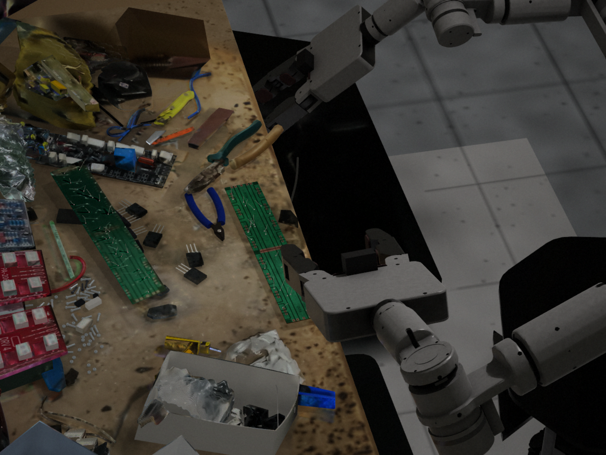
> How far is the blue handled side cutters located at [217, 202] to the surface at [318, 71]?
0.70 m
> Where along the depth axis is the blue handled side cutters located at [217, 202], counting from the camera?
2.70 m
> In the actual world, the surface at [230, 145] is how far from the black circuit board located at [105, 165]?
0.19 m
> Report the depth value at the surface at [88, 309].
2.54 m
